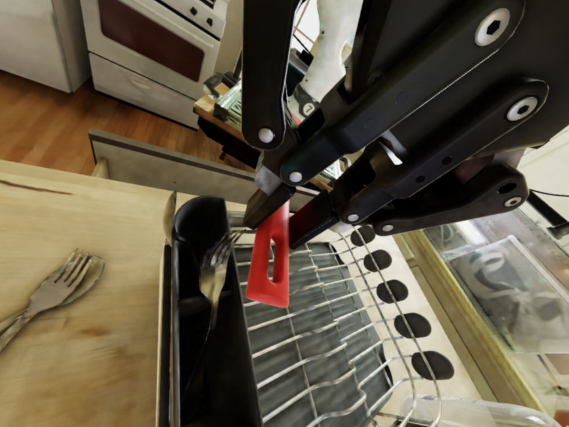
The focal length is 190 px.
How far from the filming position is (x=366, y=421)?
0.28m

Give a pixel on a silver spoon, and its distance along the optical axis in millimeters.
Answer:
(175, 236), 161 millimeters

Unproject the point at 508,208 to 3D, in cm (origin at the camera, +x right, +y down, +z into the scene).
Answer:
(9.6, -0.2, 8.1)

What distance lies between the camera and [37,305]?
0.644ft

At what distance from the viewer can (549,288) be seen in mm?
710

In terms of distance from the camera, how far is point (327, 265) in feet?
1.45

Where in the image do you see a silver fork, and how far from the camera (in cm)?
[41, 296], 20.2 cm

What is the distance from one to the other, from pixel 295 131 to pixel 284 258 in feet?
0.20

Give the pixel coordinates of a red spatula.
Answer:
(267, 231)

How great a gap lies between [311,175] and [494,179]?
71 millimetres

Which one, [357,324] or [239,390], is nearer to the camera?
[239,390]

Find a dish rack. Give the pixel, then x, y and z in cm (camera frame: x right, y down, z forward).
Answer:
(411,329), at (22.5, 20.7, 33.4)

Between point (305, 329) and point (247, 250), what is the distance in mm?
168

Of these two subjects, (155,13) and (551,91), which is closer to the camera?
(551,91)

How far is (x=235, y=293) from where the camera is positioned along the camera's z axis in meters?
0.17

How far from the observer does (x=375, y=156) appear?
8.4cm

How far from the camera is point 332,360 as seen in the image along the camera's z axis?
1.039 ft

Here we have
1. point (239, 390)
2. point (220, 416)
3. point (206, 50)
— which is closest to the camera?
point (239, 390)

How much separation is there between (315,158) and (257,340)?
0.947ft

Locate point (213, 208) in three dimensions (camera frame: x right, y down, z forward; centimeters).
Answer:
(-8.6, -0.6, 22.4)

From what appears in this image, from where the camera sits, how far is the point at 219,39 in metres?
1.35
